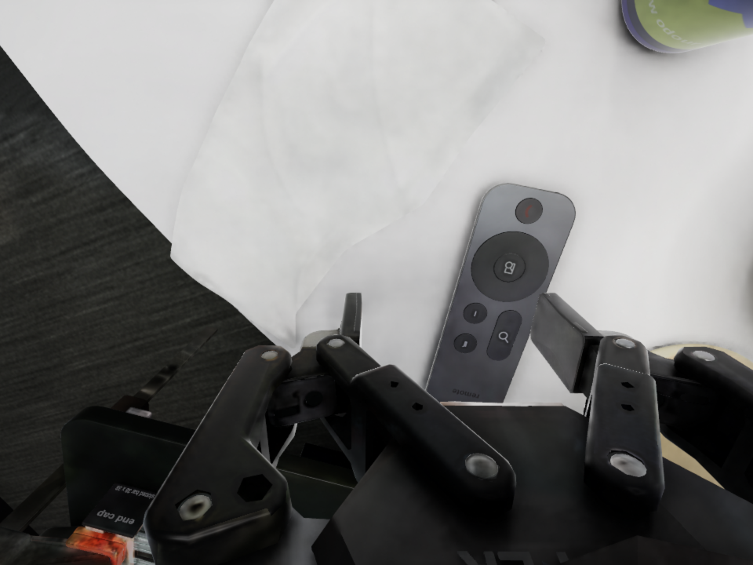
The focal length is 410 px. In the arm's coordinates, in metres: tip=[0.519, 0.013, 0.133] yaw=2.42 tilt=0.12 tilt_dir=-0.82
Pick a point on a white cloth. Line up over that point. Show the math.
White cloth: at (343, 164)
Spot straight below the gripper: (437, 261)
Offset right in the picture: about -0.052 m
Offset up in the picture: about 0.052 m
Picture right, in the arm's axes = (cos(yaw), sin(yaw)) = (cos(2.42), sin(2.42)) = (-0.751, 0.661)
Picture up, in the arm's axes = (-sin(yaw), cos(yaw)) = (-0.661, -0.751)
Move = offset right * picture right + offset up * picture up = -0.052 * (-0.751, 0.661) + 0.052 * (-0.661, -0.751) = (0.005, -0.073) m
New position = tip + move = (0.519, 0.013) + (0.005, -0.073) = (0.524, -0.060) m
Length of the move = sqrt(0.005^2 + (-0.073)^2) = 0.073 m
Lined up to begin with (within 0.02 m)? 0.073 >= 0.02, so no
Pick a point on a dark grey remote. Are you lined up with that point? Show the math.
Dark grey remote: at (504, 286)
Spot straight below the gripper: (437, 261)
Offset right in the picture: about 0.035 m
Offset up in the picture: about -0.010 m
Picture right, in the arm's axes = (cos(yaw), sin(yaw)) = (cos(2.42), sin(2.42)) = (-0.751, 0.661)
Picture up, in the arm's axes = (-sin(yaw), cos(yaw)) = (-0.661, -0.751)
Move = offset right * picture right + offset up * picture up = 0.035 * (-0.751, 0.661) + (-0.010) * (-0.661, -0.751) = (-0.020, 0.031) m
New position = tip + move = (0.519, 0.013) + (-0.020, 0.031) = (0.499, 0.044) m
Length of the move = sqrt((-0.020)^2 + 0.031^2) = 0.037 m
Lined up (within 0.02 m)? 0.037 >= 0.02, so no
